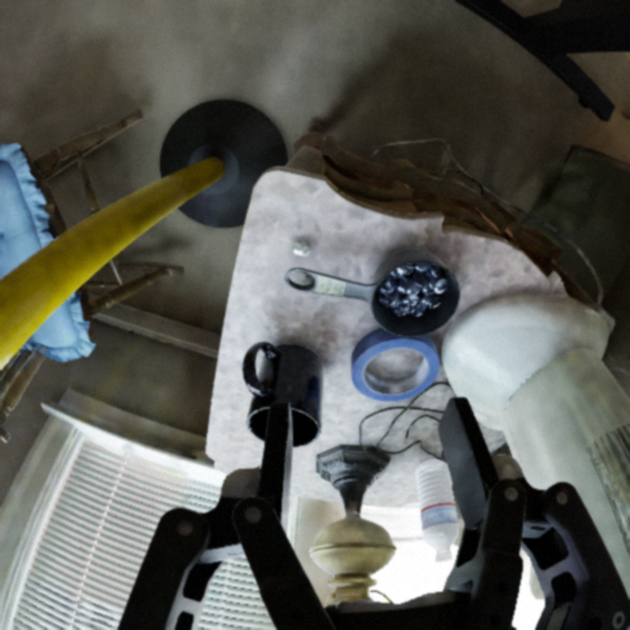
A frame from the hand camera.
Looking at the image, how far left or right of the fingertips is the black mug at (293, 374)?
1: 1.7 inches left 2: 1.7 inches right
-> 1
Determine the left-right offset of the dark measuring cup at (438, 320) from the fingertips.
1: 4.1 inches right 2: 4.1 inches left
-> 1
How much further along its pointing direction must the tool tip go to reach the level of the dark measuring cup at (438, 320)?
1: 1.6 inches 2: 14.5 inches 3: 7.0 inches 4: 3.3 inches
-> 3
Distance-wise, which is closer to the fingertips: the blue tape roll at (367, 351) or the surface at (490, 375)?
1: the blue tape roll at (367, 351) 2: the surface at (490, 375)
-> 1
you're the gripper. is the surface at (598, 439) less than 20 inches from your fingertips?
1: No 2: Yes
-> 2
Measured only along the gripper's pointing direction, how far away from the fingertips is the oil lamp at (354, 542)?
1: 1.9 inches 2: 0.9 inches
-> 1
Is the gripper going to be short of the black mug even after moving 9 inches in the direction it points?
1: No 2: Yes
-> 1
